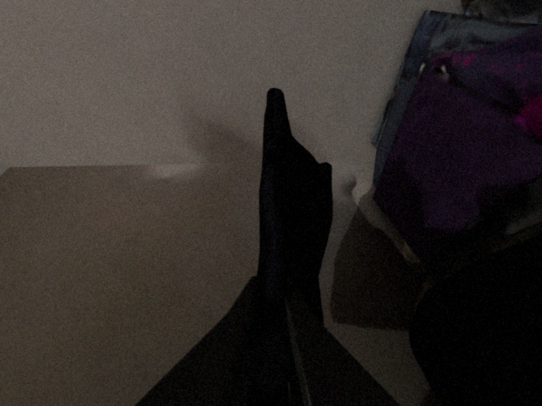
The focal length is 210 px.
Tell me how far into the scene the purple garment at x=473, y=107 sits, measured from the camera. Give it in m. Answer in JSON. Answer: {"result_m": 0.221}
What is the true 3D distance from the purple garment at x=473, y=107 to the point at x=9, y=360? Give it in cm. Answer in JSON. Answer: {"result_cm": 75.7}
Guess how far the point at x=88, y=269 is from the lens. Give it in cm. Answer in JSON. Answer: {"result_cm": 43.7}
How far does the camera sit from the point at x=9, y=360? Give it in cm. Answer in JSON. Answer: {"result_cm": 35.3}
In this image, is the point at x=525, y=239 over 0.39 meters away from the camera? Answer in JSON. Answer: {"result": false}
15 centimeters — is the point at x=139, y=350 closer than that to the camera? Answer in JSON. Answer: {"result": false}
